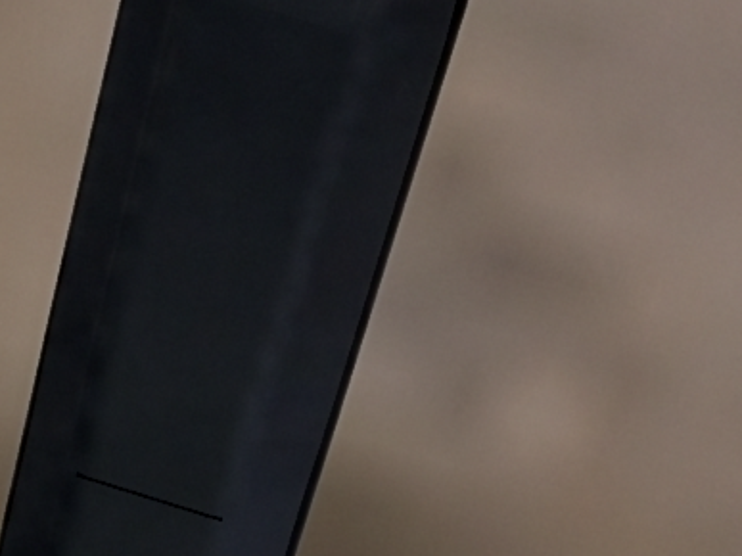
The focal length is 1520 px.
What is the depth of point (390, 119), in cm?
20.2
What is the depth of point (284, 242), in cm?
20.1
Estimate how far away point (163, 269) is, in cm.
20.4
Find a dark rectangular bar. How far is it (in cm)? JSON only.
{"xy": [221, 271], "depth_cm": 20.3}
